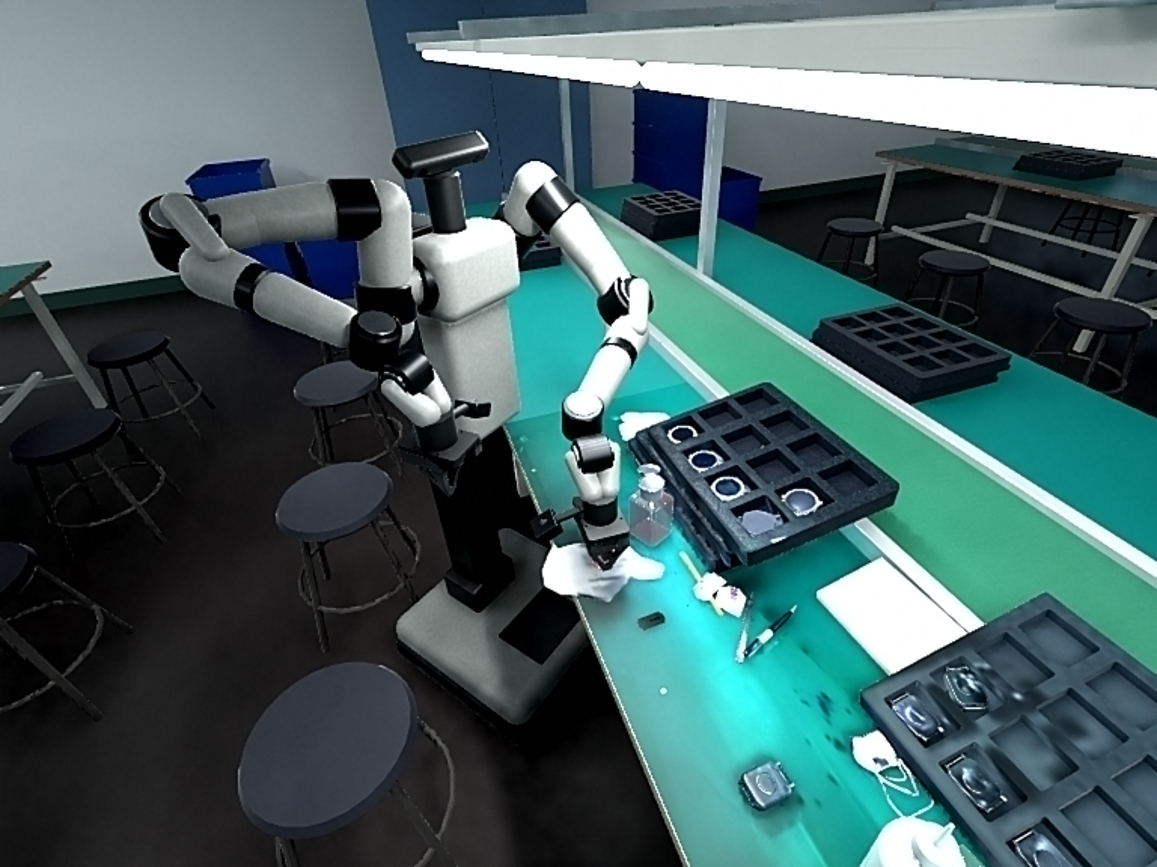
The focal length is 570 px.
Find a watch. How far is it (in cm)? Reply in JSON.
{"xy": [767, 778], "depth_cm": 66.9}
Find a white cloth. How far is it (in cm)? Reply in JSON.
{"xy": [562, 572], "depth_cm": 95.2}
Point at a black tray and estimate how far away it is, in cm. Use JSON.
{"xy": [1067, 712], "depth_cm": 67.7}
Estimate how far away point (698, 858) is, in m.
0.620
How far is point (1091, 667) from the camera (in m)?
0.691
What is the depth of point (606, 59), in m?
0.731
